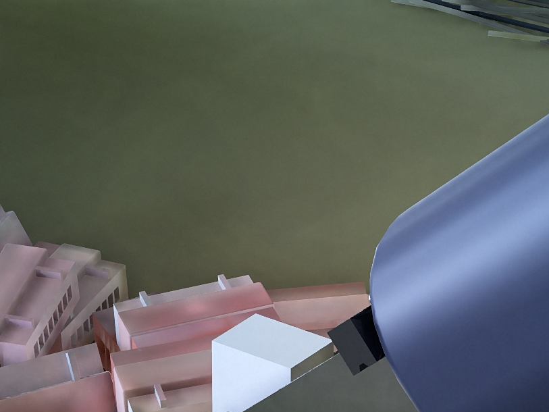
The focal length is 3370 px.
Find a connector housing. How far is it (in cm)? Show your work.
Location: (217, 311)
Opposite edges: (115, 326), (268, 294)
Size in the image = sqrt((268 - 115)^2 + (326 - 294)^2) = 156 px
Real size ≈ 3.2 cm
Distance from the camera = focal length * real size / size in the image = 3370 * 3.2 / 156 = 69.1 cm
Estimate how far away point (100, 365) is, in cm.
68.4
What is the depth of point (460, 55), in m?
0.835
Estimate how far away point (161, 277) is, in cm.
75.0
